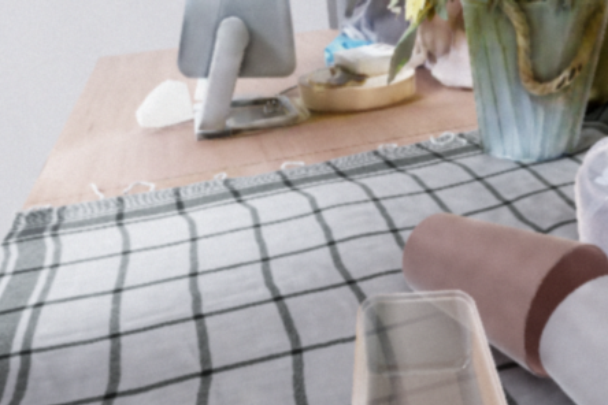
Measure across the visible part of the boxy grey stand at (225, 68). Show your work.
Physical span: about 14.6 cm
Edge pixels: (179, 71), (296, 65)
Span in pixels = sqrt((296 - 179)^2 + (71 - 65)^2) = 117 px
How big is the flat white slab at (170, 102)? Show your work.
Physical span: about 7.7 cm
Edge pixels: (135, 111), (190, 97)
Span in pixels = sqrt((190 - 135)^2 + (111 - 97)^2) = 57 px
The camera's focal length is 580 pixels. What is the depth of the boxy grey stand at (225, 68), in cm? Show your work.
Depth = focal length * physical span / span in pixels = 580 * 14.6 / 117 = 72.4 cm
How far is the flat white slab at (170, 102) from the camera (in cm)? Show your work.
Depth = focal length * physical span / span in pixels = 580 * 7.7 / 57 = 78.4 cm
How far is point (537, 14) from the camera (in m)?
0.517
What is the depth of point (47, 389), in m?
0.343
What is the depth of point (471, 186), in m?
0.559
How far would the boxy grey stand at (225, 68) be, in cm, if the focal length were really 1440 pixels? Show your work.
Depth = focal length * physical span / span in pixels = 1440 * 14.6 / 117 = 179.7 cm
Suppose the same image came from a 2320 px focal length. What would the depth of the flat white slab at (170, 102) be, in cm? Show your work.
Depth = focal length * physical span / span in pixels = 2320 * 7.7 / 57 = 313.4 cm
